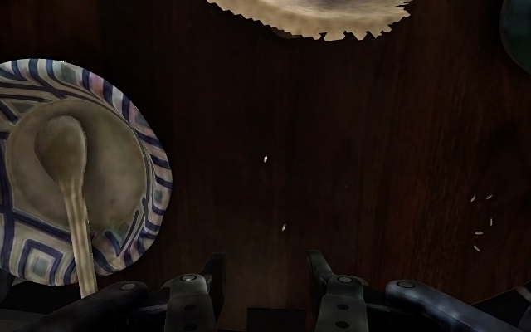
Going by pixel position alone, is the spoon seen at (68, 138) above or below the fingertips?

above

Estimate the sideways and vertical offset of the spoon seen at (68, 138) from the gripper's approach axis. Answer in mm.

left by 139 mm; up by 69 mm

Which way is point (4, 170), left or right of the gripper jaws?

left

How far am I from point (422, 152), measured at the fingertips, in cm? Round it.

15 cm

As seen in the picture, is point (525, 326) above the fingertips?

no

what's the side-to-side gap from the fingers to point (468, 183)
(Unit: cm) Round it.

right by 16 cm

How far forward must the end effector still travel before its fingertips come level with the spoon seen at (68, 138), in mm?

66 mm

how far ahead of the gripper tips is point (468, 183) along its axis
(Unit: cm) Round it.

8 cm

